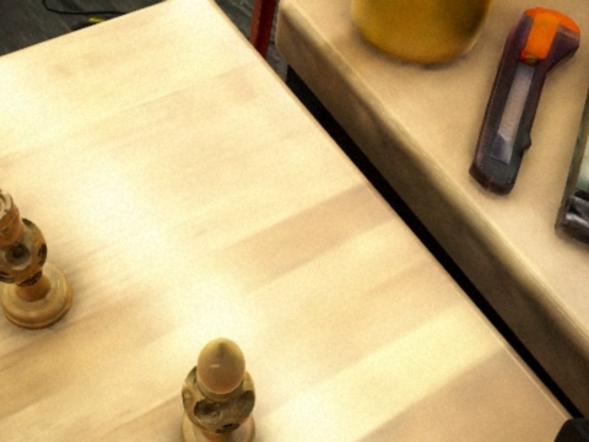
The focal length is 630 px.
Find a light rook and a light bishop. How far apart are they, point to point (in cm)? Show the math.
Light rook: at (3, 246), depth ≈ 22.9 cm
Light bishop: at (220, 392), depth ≈ 19.2 cm
Difference in the image plane ≈ 9.1 cm
Depth difference = 22.9 - 19.2 = 3.7 cm
Distance = √(difference in the image plane² + depth difference²) = √(9.1² + 3.7²) = 9.8 cm
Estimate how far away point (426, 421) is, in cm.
25.9
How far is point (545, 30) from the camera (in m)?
0.375
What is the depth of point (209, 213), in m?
0.313
